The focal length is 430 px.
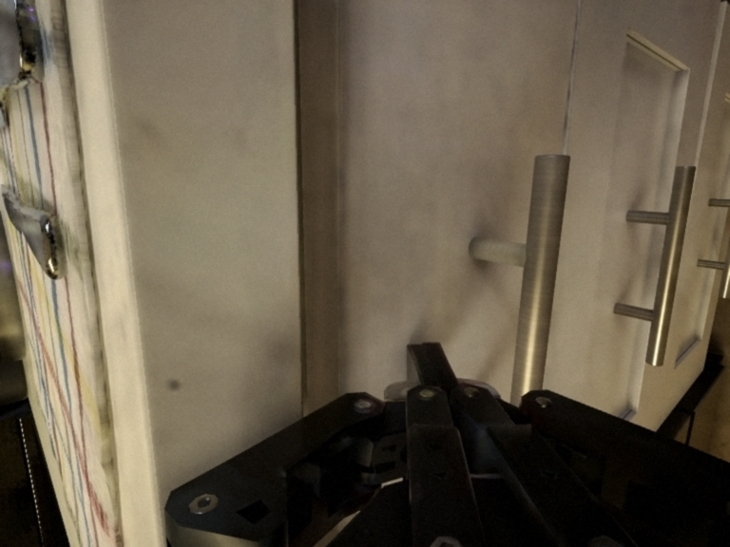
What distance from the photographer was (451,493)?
79 mm

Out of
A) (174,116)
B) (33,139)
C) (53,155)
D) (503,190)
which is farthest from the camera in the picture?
(503,190)

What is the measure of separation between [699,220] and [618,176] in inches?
9.32

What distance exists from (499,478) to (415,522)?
30 millimetres

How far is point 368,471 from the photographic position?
117 millimetres

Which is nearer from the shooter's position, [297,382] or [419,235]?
[297,382]

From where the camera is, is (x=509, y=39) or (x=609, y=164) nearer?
(x=509, y=39)

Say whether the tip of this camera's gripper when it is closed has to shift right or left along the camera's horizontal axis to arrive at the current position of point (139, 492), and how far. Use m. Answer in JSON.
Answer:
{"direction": "left", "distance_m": 0.077}

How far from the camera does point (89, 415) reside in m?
0.123

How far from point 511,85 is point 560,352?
0.165 meters

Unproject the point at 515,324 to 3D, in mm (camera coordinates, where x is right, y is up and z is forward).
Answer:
(79, -27, 225)

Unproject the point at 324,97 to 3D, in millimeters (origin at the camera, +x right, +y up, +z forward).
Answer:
(-12, 53, 129)

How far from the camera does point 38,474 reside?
567 mm

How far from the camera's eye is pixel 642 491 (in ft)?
0.357

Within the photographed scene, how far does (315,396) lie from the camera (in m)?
0.158

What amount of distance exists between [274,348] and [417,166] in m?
0.083

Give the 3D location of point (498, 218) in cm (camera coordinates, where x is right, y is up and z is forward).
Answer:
(6.0, 2.5, 19.5)

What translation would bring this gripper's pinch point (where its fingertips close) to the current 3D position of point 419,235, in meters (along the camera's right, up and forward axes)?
(-0.002, 0.050, -0.010)

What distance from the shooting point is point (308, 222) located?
5.70 inches

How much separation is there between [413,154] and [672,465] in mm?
112

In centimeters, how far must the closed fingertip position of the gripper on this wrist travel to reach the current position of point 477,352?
4.6

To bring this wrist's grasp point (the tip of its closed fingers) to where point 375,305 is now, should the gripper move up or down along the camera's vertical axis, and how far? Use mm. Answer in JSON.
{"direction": "up", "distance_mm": 25}

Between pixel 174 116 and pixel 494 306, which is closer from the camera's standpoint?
pixel 174 116

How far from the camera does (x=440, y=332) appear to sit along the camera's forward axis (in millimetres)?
180

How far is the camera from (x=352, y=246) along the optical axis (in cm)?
13.8

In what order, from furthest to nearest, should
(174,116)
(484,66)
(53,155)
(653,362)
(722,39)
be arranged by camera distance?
(722,39) → (653,362) → (484,66) → (53,155) → (174,116)

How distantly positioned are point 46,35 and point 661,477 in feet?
0.530
